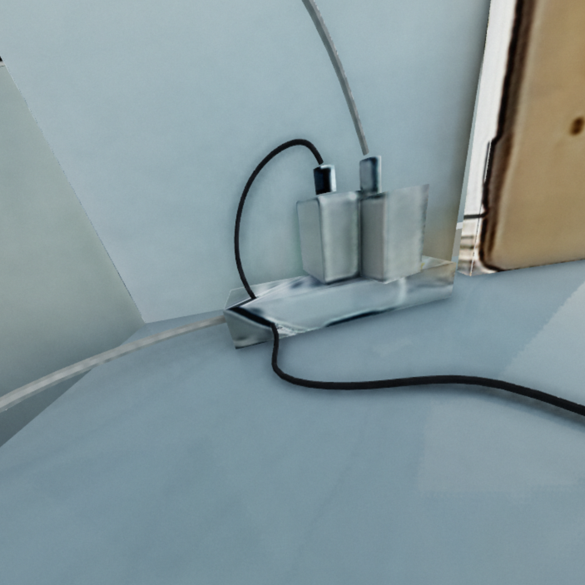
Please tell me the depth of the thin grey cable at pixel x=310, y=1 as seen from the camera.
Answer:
7.1cm
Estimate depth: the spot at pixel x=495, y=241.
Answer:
16.0cm
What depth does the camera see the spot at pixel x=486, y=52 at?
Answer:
13.3cm
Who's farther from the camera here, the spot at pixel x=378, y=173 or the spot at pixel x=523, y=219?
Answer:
the spot at pixel x=523, y=219
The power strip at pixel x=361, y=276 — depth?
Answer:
13.6cm
